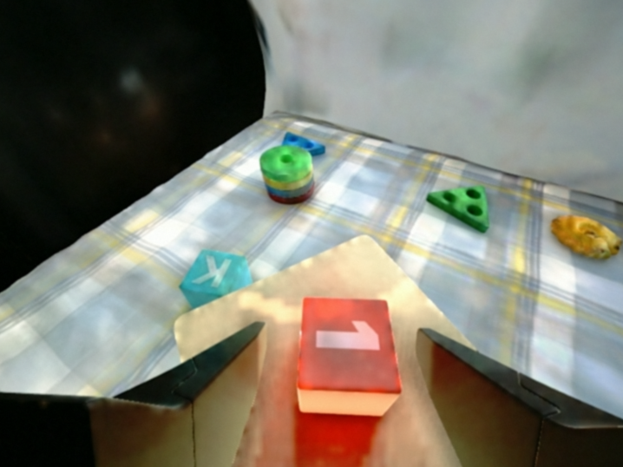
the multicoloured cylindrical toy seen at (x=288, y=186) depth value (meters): 0.234
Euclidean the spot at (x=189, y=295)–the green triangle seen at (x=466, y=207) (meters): 0.218
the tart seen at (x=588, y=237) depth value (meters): 0.210
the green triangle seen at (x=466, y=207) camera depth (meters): 0.235
